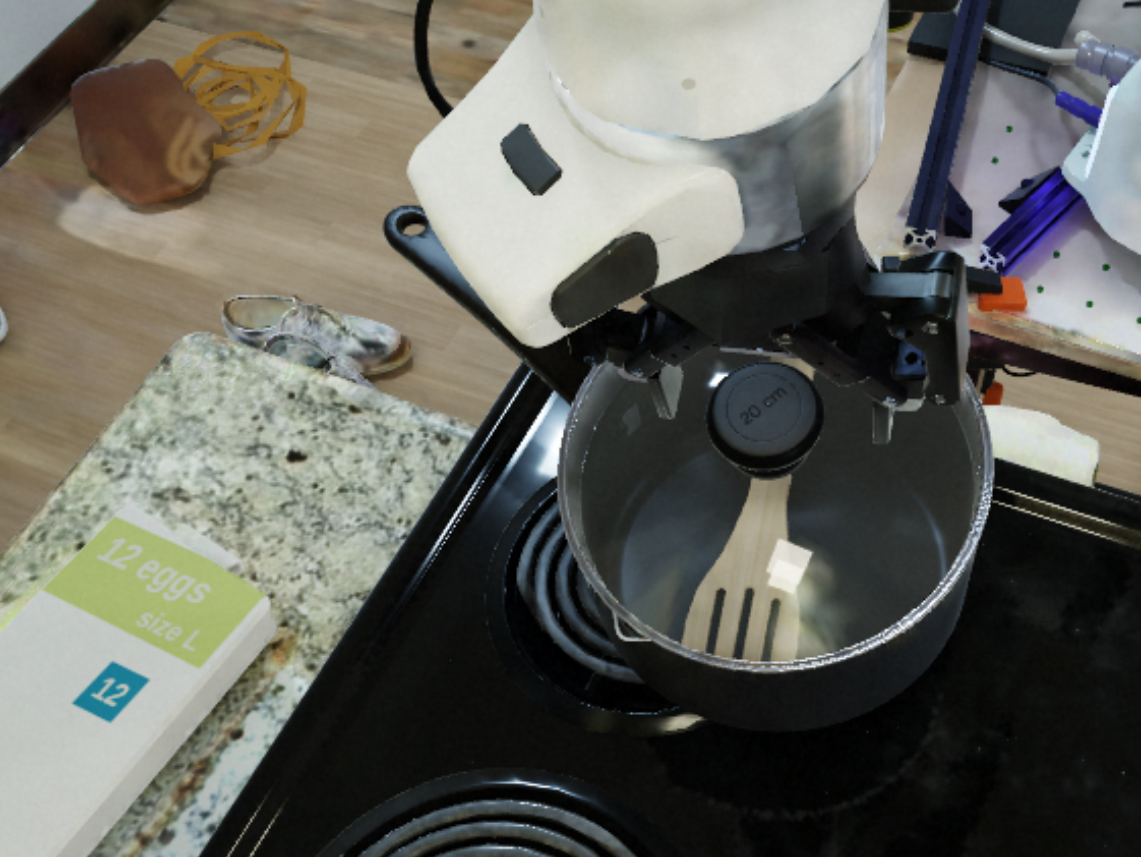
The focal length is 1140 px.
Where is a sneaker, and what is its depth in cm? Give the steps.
Pixel: (379, 347)
Edges: (222, 308), (410, 356)
Size in the image = sqrt((410 - 222)**2 + (356 - 308)**2) = 194 px
Physical size ~ 31.8 cm
Distance = focal length * physical size / size in the image = 1140 * 31.8 / 194 = 186.9 cm
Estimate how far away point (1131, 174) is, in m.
0.840
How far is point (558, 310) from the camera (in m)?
0.295
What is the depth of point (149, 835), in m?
0.658
